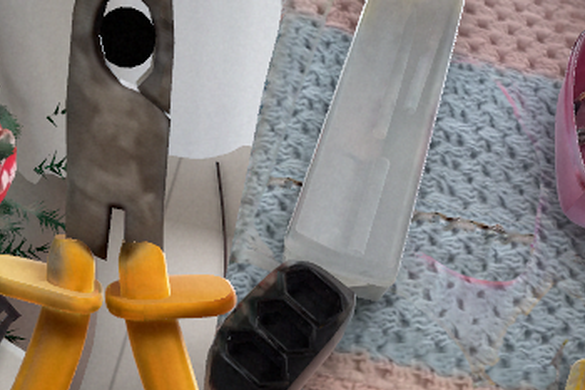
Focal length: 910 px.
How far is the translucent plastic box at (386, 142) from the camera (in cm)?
48.9
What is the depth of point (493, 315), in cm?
49.6
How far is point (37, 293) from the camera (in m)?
0.15
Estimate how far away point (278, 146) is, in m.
0.53
